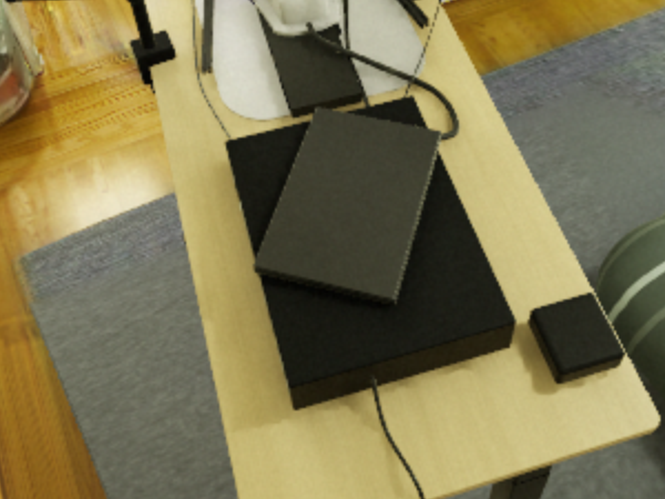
Is the width of the laptop at pixel [342, 191] above 0.1 m?
(A) No
(B) Yes
Answer: (B)
How far into the scene is the laptop at pixel [342, 191], counting from the camera?
(A) 3.04 m
(B) 1.49 m
(C) 0.73 m
Answer: (B)
